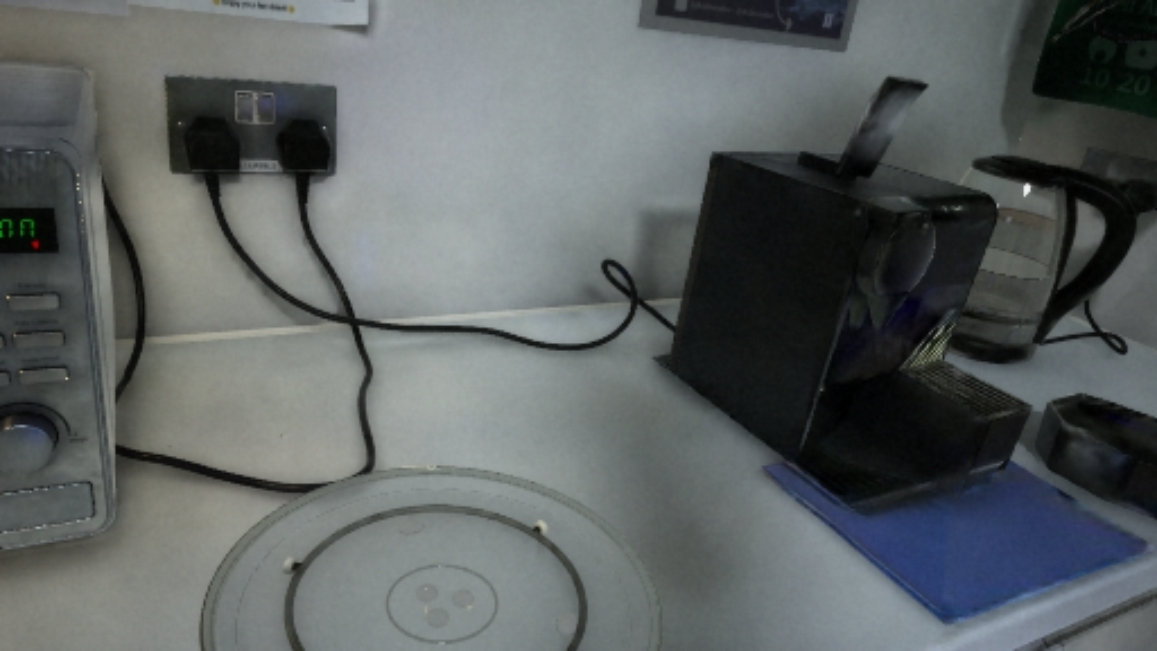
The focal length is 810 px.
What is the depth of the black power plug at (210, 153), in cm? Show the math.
Actual span ≈ 4.9 cm
Endpoints: (191, 169), (237, 134)
Apparent span = √((237 - 191)² + (169 - 134)²) = 58 px
Depth = focal length × actual span / apparent span = 810 × 4.9 / 58 = 68.4 cm
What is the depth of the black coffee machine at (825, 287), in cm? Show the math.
Actual span ≈ 31.9 cm
Endpoints: (802, 151), (864, 508)
Apparent span = √((864 - 802)² + (508 - 151)²) = 362 px
Depth = focal length × actual span / apparent span = 810 × 31.9 / 362 = 71.4 cm
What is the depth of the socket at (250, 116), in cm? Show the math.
Actual span ≈ 8.4 cm
Endpoints: (249, 173), (251, 79)
Apparent span = √((251 - 249)² + (173 - 79)²) = 94 px
Depth = focal length × actual span / apparent span = 810 × 8.4 / 94 = 72.4 cm
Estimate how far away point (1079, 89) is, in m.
1.074
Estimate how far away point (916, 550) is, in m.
0.613
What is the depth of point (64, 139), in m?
0.435
